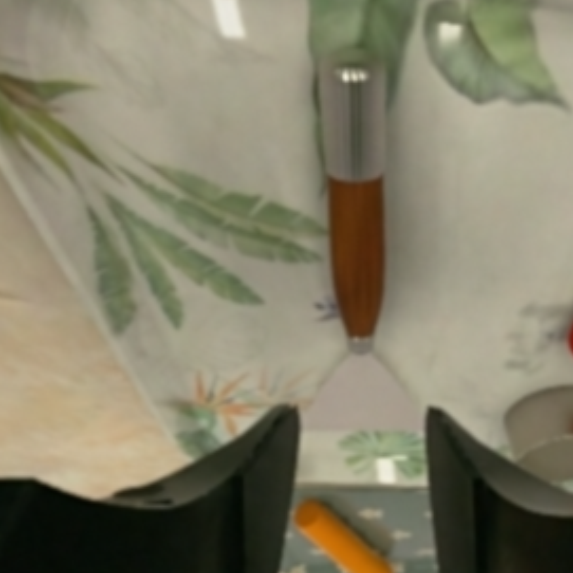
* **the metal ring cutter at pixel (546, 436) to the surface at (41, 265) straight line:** 0.274 m
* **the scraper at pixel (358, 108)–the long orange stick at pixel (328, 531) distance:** 0.361 m
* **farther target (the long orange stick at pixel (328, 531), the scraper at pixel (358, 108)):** the long orange stick
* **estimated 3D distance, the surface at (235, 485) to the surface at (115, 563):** 0.038 m
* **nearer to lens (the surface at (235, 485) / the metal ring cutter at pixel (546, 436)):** the surface at (235, 485)
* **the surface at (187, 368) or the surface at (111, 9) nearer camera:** the surface at (111, 9)
